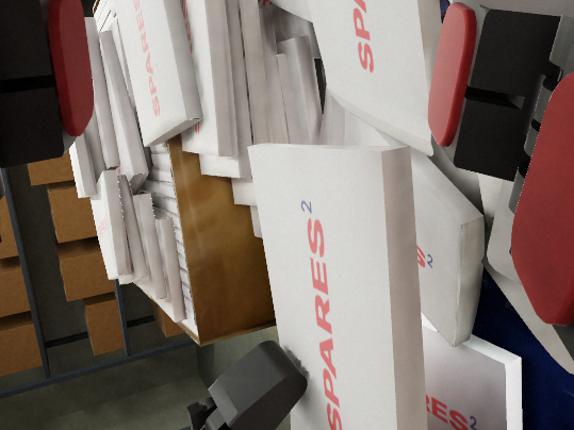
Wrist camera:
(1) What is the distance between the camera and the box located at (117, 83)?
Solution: Roughly 0.695 meters.
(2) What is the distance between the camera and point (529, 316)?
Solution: Roughly 0.342 meters.
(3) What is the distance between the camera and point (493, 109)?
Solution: Roughly 0.128 meters.
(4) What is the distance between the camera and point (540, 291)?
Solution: Roughly 0.082 meters.
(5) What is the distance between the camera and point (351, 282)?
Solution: Roughly 0.274 meters.
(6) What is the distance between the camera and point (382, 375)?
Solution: Roughly 0.265 meters.
